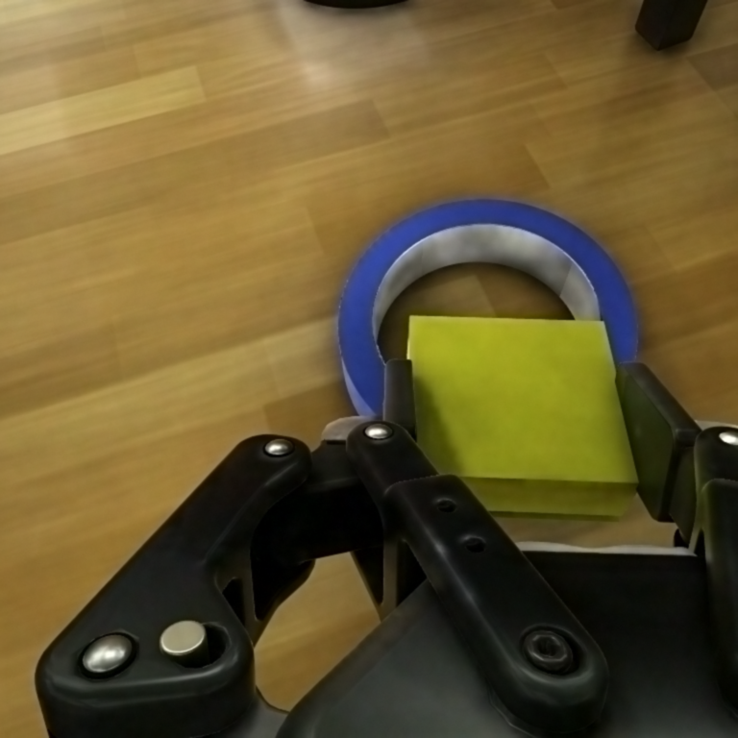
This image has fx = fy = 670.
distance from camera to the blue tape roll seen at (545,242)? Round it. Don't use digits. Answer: Twenty-four centimetres.
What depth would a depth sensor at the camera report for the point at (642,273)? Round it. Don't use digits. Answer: Twenty-six centimetres.
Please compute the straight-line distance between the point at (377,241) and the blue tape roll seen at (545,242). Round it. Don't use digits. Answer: Six centimetres.
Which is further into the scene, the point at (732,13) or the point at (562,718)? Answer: The point at (732,13).
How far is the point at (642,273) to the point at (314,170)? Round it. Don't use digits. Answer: Fourteen centimetres.
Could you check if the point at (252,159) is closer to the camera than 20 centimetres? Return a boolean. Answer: False
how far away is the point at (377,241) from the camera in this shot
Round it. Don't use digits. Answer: Twenty-four centimetres.
